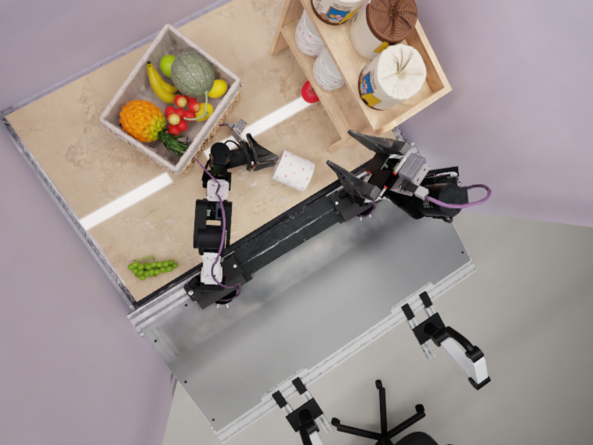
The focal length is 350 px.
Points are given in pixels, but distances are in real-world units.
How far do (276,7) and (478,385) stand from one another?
147.8 cm

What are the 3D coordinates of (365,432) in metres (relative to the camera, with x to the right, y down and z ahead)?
(0.432, 1.314, 2.173)

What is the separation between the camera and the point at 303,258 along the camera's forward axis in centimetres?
129.3

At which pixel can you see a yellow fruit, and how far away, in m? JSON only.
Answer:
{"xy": [154, 79], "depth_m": 1.001}

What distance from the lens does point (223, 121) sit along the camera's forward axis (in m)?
1.183

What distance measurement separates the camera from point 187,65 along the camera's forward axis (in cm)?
96.1

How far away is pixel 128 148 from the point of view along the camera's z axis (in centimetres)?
114.5

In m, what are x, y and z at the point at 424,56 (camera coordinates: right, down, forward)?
(0.304, -0.394, 0.817)

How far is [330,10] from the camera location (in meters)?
0.744

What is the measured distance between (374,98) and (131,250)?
92.0cm

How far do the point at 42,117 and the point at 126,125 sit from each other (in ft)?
1.121

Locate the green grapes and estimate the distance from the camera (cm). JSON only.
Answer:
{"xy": [134, 267], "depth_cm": 115.4}

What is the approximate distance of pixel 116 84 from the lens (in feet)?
3.669

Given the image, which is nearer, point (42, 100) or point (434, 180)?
point (434, 180)

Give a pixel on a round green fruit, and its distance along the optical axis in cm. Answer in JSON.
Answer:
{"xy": [195, 72], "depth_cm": 96.7}

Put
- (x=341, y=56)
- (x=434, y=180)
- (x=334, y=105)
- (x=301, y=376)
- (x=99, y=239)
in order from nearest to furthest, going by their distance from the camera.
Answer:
(x=434, y=180) < (x=341, y=56) < (x=334, y=105) < (x=99, y=239) < (x=301, y=376)

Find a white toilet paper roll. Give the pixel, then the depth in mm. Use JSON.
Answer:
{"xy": [293, 171], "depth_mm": 1151}

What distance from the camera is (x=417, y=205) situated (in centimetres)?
63.0

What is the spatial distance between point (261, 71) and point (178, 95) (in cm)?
32.5

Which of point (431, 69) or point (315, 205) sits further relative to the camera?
point (315, 205)

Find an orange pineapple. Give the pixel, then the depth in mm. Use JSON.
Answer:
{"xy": [140, 124], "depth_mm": 971}

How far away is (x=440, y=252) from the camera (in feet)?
4.597
